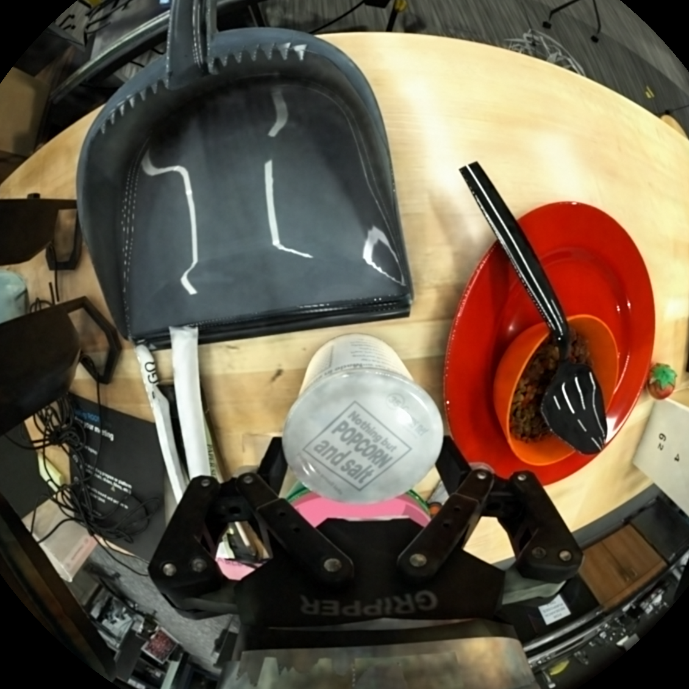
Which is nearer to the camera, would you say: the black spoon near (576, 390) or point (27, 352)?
point (27, 352)

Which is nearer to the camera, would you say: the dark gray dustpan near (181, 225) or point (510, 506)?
point (510, 506)

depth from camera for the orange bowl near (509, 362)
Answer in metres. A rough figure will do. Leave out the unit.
0.18

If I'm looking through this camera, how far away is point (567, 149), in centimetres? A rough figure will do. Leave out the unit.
17

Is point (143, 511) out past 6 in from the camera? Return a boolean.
true

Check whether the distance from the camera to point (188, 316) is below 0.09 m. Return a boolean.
false

